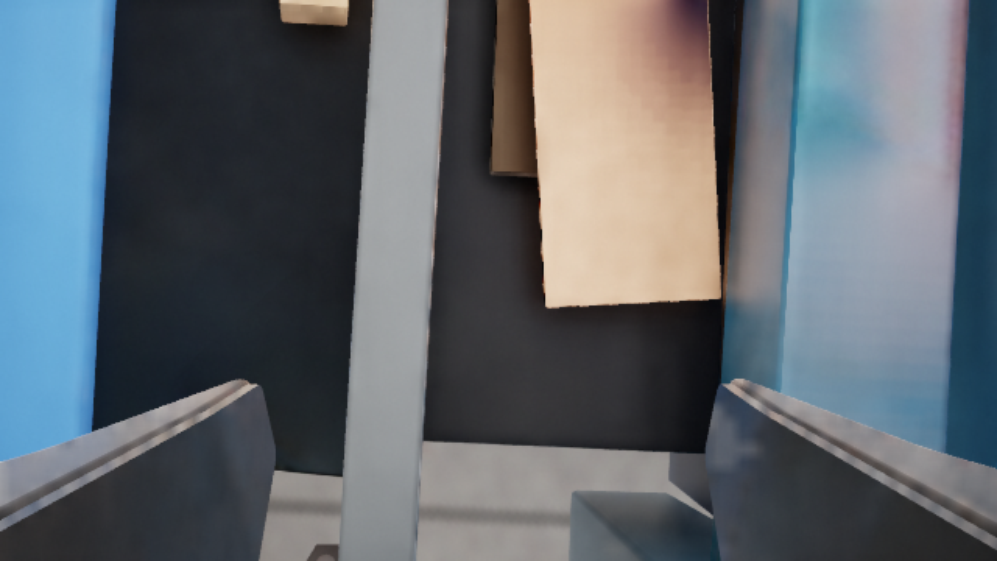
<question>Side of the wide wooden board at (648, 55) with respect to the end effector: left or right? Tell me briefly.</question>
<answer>Confirmed: right.</answer>
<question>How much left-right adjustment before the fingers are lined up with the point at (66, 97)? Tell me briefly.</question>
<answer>Estimate: 150 mm to the left.</answer>
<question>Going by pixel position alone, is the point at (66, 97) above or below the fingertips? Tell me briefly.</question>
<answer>In the photo, the point at (66, 97) is above the fingertips.</answer>
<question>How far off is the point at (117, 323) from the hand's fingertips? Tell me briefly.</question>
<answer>roughly 332 mm</answer>
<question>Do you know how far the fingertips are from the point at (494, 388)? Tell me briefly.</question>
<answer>Roughly 306 mm.</answer>
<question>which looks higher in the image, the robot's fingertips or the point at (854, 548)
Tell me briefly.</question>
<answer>The robot's fingertips are higher in the image.</answer>
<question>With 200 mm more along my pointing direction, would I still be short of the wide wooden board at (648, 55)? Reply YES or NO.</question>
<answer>YES</answer>
